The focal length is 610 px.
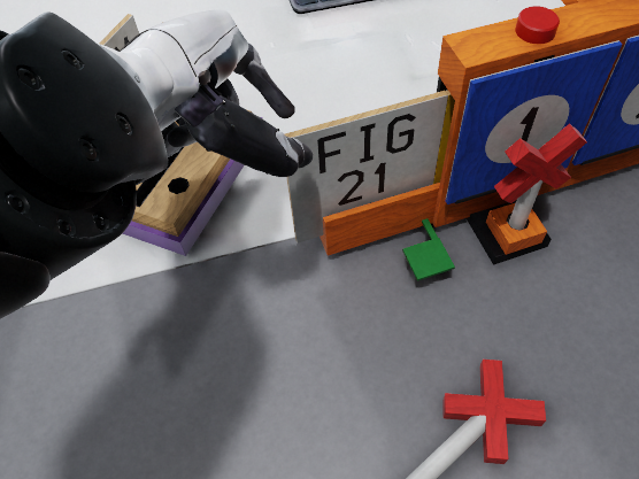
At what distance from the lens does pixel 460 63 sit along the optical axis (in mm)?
344

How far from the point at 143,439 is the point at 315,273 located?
0.163 meters

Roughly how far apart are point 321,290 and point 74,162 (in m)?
0.324

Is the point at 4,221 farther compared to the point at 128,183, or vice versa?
the point at 128,183

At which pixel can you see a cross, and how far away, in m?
(544,165), 0.388 m

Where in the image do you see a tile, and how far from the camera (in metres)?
[401, 140], 0.393 metres

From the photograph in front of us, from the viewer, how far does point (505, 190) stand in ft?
1.326

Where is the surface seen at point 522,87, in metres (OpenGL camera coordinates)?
(0.124, 0.092, -0.360)

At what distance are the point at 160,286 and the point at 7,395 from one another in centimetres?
12.1

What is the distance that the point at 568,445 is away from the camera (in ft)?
1.269

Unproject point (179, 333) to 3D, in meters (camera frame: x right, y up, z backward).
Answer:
(-0.100, -0.067, -0.444)

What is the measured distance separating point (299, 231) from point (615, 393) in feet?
0.795

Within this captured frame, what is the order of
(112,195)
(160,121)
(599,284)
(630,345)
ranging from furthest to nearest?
(599,284)
(630,345)
(160,121)
(112,195)

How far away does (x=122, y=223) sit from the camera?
17.1cm

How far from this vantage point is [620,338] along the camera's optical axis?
42.4cm

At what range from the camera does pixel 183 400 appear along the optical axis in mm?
417

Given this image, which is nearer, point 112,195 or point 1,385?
point 112,195

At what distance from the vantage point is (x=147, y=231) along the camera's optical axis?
468 mm

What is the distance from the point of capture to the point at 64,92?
15.0cm
